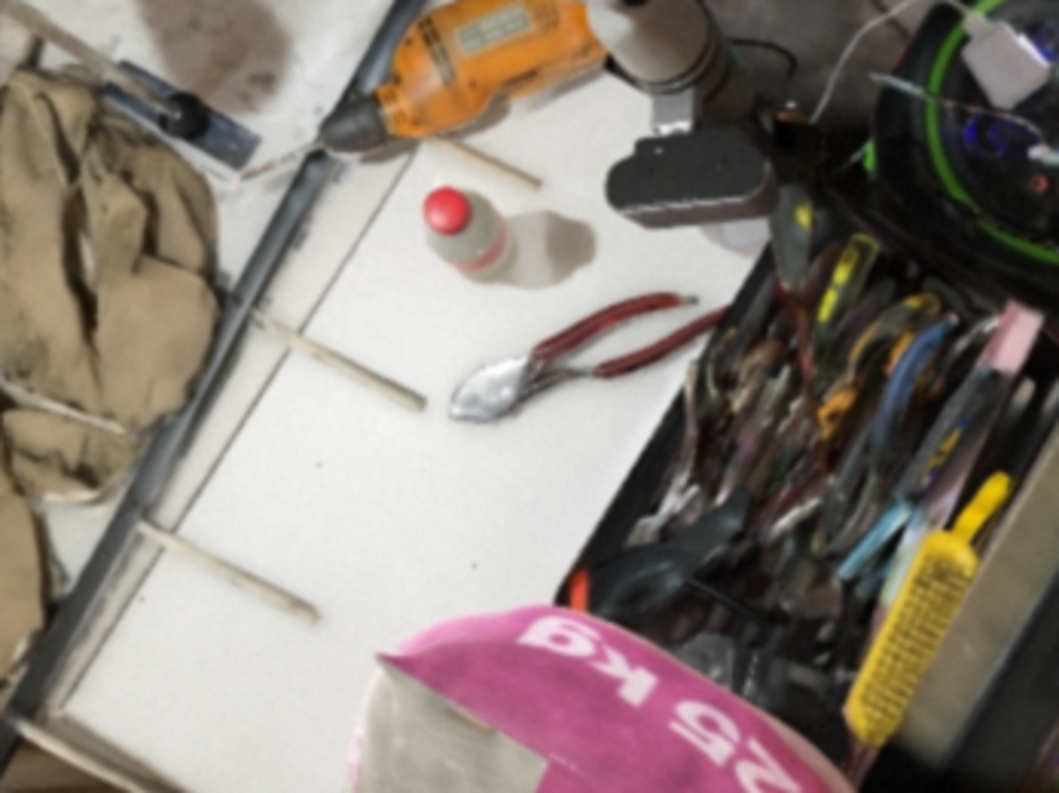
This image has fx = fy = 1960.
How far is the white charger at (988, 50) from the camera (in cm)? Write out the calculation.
True span ≈ 7.4 cm
Opposite edges: (964, 21), (1027, 97)
Span in pixels = √((1027 − 964)² + (97 − 21)²) = 99 px
Distance = focal length × true span / span in pixels = 1960 × 7.4 / 99 = 146.5 cm
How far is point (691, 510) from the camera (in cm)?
137.5
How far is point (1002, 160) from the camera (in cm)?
145.1
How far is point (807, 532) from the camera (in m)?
1.360
